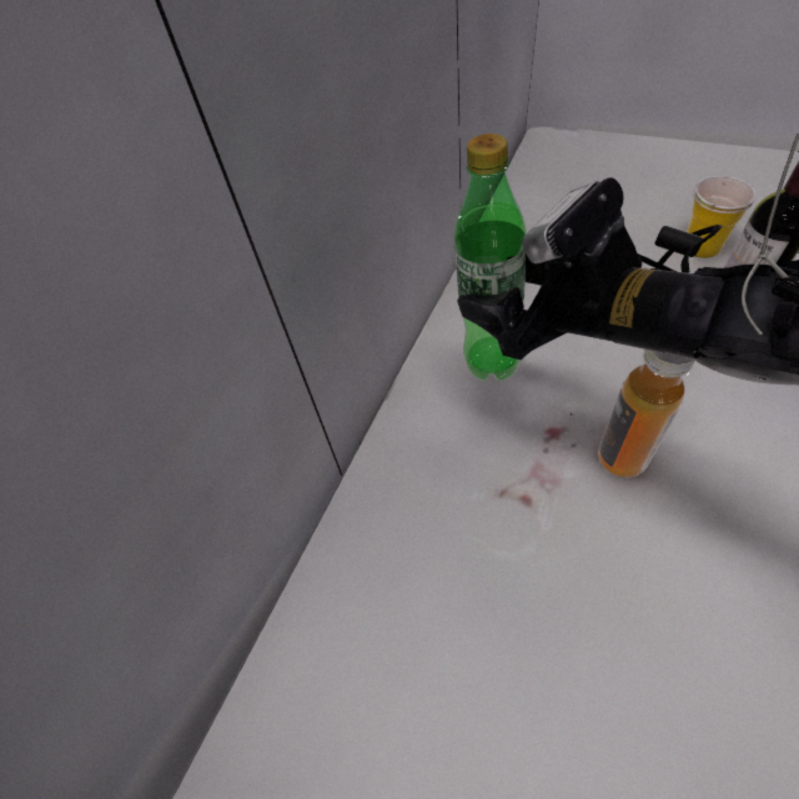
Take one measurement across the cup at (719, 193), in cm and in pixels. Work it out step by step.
Physical size ≈ 7.5 cm
Endpoints: (695, 193), (755, 193)
Size in pixels = 755 - 695 = 60 px
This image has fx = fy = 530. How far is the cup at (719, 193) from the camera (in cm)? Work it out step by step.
Depth = focal length * physical size / size in pixels = 530 * 7.5 / 60 = 66.2 cm
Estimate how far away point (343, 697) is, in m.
0.486
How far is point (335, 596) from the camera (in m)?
0.540
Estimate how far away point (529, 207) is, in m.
0.872
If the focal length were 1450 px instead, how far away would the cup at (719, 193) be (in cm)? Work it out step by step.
Depth = focal length * physical size / size in pixels = 1450 * 7.5 / 60 = 181.2 cm
